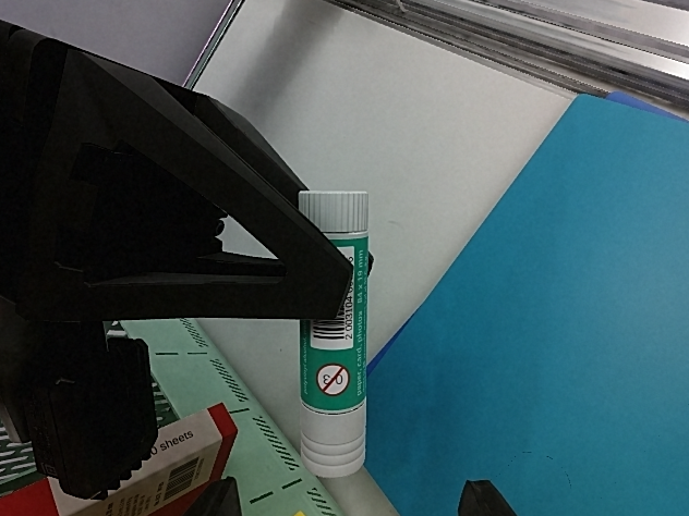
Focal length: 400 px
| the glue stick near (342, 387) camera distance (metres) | 0.11 |
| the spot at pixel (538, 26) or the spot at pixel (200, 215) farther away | spot at pixel (538, 26) |
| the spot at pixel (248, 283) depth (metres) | 0.10 |
